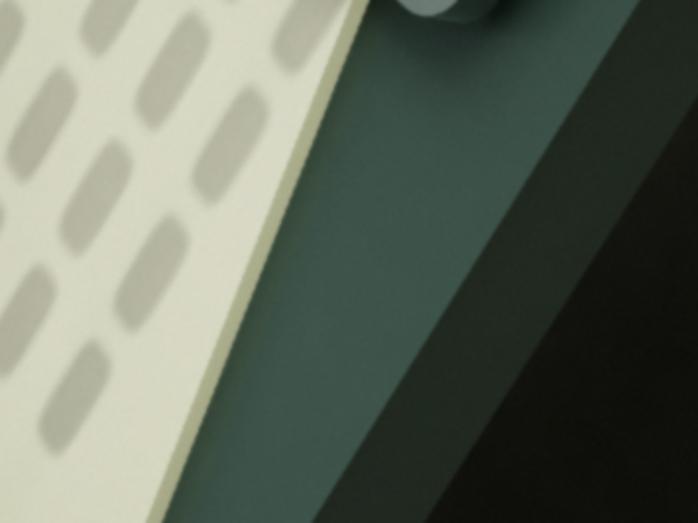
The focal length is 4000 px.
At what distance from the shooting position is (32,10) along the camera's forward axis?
2.109 feet

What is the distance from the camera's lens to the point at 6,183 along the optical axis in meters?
0.644

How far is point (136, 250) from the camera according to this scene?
2.042 feet

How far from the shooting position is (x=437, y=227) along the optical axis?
58.6 cm

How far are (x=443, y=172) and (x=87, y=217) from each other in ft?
0.234

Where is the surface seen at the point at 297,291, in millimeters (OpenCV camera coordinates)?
(-8, 5, 604)

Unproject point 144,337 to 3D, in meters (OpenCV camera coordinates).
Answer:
(-0.032, 0.012, 0.620)

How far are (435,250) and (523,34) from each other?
35 millimetres

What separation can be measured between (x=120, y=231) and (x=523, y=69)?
81 millimetres

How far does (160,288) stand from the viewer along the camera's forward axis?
2.028 ft

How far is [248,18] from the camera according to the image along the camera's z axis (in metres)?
0.610

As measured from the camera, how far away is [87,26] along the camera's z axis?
2.080 ft

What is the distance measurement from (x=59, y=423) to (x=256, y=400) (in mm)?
39

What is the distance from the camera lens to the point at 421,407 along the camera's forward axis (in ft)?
1.961

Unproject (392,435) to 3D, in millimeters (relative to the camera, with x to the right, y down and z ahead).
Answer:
(6, 26, 598)

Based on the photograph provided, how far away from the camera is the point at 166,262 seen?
618 mm

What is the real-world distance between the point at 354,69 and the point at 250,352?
0.153 ft
